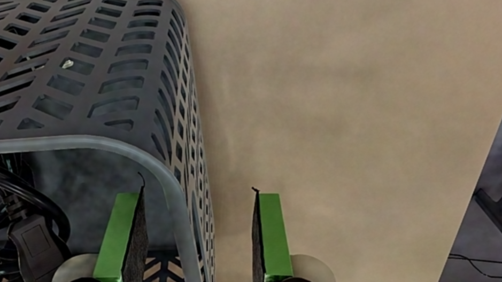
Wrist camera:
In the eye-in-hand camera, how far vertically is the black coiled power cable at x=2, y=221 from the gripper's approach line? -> down by 9.9 cm
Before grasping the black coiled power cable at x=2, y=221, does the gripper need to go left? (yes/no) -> yes
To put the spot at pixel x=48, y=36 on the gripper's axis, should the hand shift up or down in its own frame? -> up
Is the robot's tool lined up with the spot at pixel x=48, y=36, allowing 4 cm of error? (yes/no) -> no
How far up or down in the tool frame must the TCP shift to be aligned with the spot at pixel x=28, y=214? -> down by 4.8 cm
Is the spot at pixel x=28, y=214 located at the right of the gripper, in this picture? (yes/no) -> no
